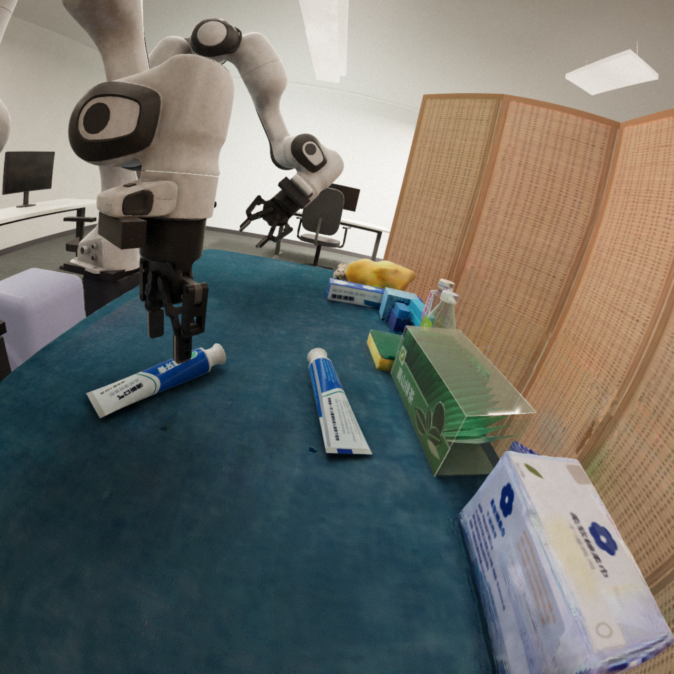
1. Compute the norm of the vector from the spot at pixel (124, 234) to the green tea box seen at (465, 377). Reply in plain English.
The estimated distance from the green tea box seen at (465, 377) to the spot at pixel (124, 234) is 40.8 cm.
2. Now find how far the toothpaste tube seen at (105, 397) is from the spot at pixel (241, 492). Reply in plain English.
The Euclidean distance from the spot at pixel (241, 492) to the toothpaste tube seen at (105, 397) measures 20.7 cm.
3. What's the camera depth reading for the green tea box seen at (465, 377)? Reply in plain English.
The distance between the lens and the green tea box seen at (465, 377) is 39.7 cm.
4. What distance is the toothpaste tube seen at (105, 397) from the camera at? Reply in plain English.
The toothpaste tube seen at (105, 397) is at a depth of 32.9 cm.
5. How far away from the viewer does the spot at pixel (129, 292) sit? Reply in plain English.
The spot at pixel (129, 292) has a depth from the camera of 64.4 cm.
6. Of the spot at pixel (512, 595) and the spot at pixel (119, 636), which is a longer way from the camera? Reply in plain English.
Ranking the spot at pixel (512, 595) and the spot at pixel (119, 636) by depth, the farther comes out as the spot at pixel (512, 595).
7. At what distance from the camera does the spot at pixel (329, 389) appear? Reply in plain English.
By my estimate, the spot at pixel (329, 389) is 43.7 cm from the camera.
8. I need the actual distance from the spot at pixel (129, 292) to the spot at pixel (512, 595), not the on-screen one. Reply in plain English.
A straight line from the spot at pixel (129, 292) to the spot at pixel (512, 595) would be 81.8 cm long.
